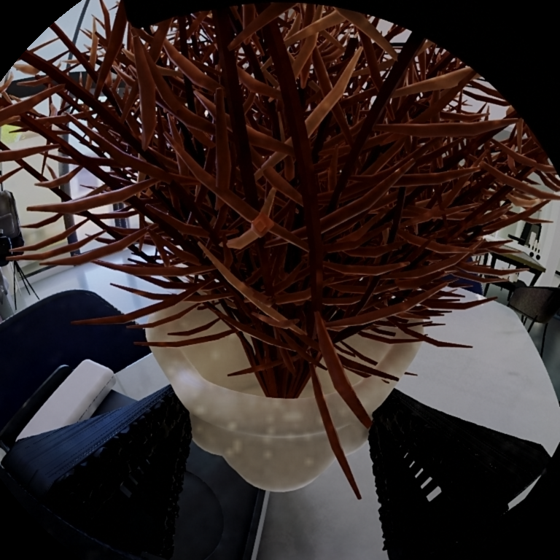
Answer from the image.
Estimate how far from the lens the reddish-brown artificial plant @ (297, 251) is. Report lengths in cm. Just the number. 5.7
Which has more distance from the camera: the spot at pixel (181, 334) or the spot at pixel (38, 343)? spot at pixel (38, 343)
Depth check: which is nearer the camera, the spot at pixel (373, 133) or the spot at pixel (370, 510)? spot at pixel (373, 133)
